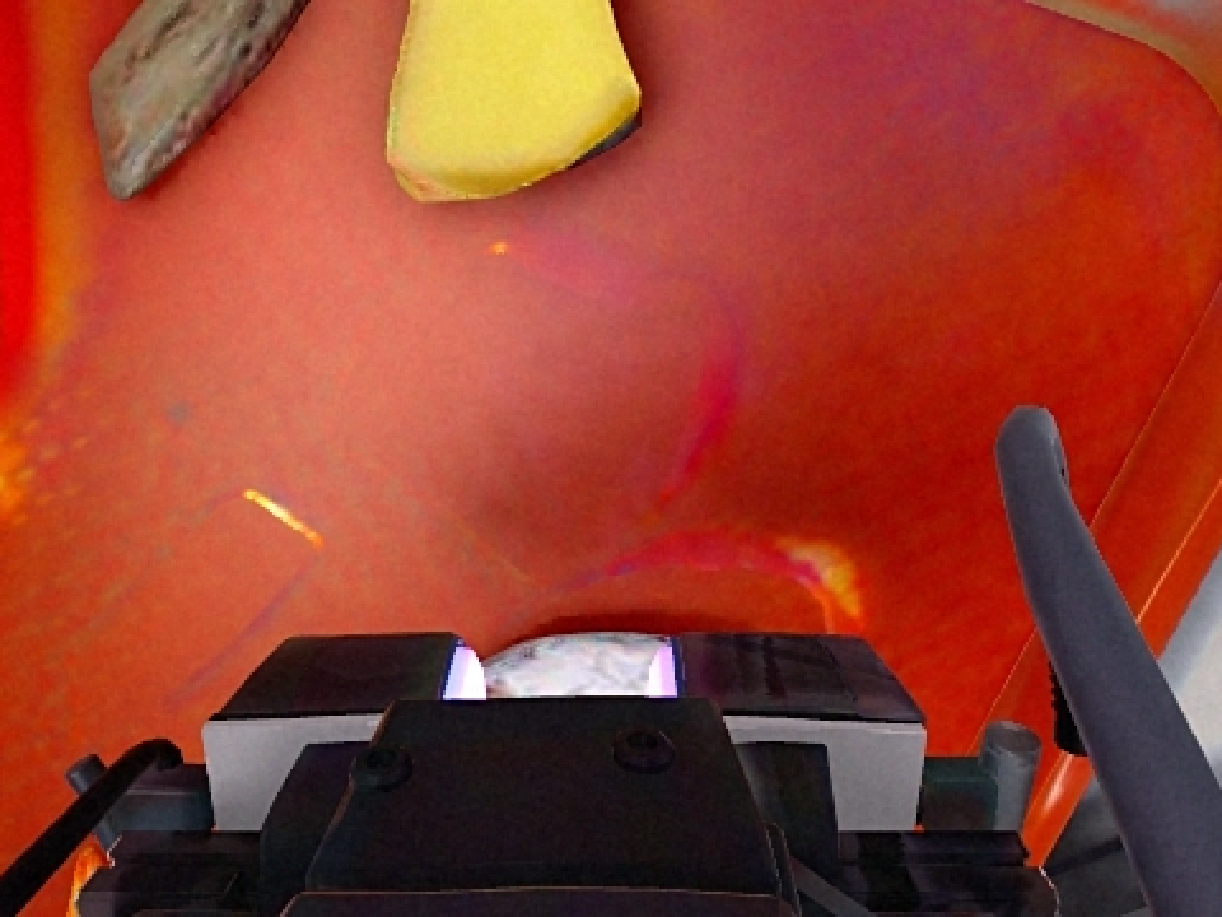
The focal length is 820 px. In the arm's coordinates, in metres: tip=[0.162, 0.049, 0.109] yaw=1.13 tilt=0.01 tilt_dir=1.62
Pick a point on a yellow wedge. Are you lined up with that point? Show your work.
Yellow wedge: pixel (540, 82)
Going straight down, the gripper lands at: (575, 542)
Offset right in the image ≈ -0.005 m
Offset up in the image ≈ 0.094 m
Image right, in the arm's axes = (cos(yaw), sin(yaw)) = (cos(1.13), sin(1.13)) = (0.427, 0.904)
Image up, in the arm's axes = (-sin(yaw), cos(yaw)) = (-0.904, 0.427)
Move = offset right × image right + offset up × image up = -0.005 × (0.427, 0.904) + 0.094 × (-0.904, 0.427) = (-0.087, 0.036) m
Goal = tip + move = (0.162, 0.049) + (-0.087, 0.036) = (0.075, 0.085) m
Distance to move = √((-0.087)² + 0.036²) = 0.094 m
Lined up (within 0.02 m)? 0.094 ≥ 0.02, so no
